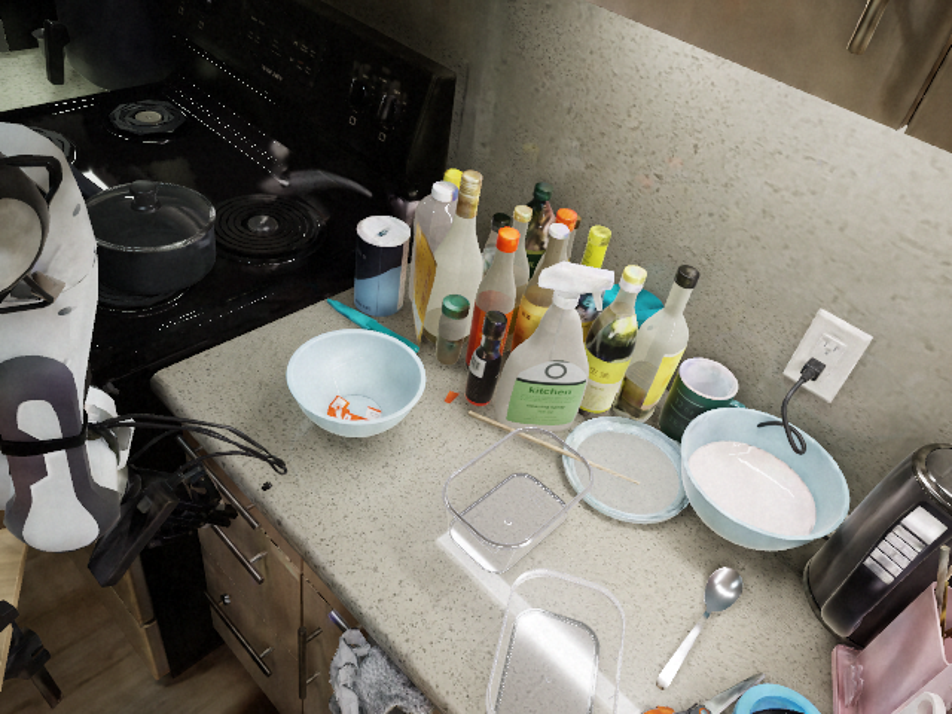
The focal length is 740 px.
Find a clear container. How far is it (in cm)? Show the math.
Pixel: (539, 464)
Edges: (455, 544), (568, 444)
Apparent size = sqrt((568 - 455)^2 + (544 - 444)^2) = 151 px
Physical size: about 19.5 cm
Distance from the camera = focal length * physical size / apparent size = 740 * 19.5 / 151 = 95.6 cm
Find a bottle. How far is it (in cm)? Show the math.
Pixel: (653, 345)
Edges: (638, 333), (682, 353)
Apparent size = sqrt((682 - 638)^2 + (353 - 333)^2) = 48 px
Physical size: about 6.7 cm
Distance from the camera = focal length * physical size / apparent size = 740 * 6.7 / 48 = 103.3 cm
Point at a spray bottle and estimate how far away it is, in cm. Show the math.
Pixel: (558, 351)
Edges: (508, 358), (587, 381)
Apparent size = sqrt((587 - 508)^2 + (381 - 358)^2) = 82 px
Physical size: about 11.5 cm
Distance from the camera = focal length * physical size / apparent size = 740 * 11.5 / 82 = 103.8 cm
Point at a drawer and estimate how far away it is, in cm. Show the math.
Pixel: (240, 616)
Edges: (206, 580), (303, 706)
Apparent size = sqrt((303 - 206)^2 + (706 - 580)^2) = 159 px
Physical size: about 30.9 cm
Distance from the camera = focal length * physical size / apparent size = 740 * 30.9 / 159 = 143.8 cm
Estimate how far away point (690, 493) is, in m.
0.949
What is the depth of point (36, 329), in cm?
59.6
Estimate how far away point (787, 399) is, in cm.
95.1
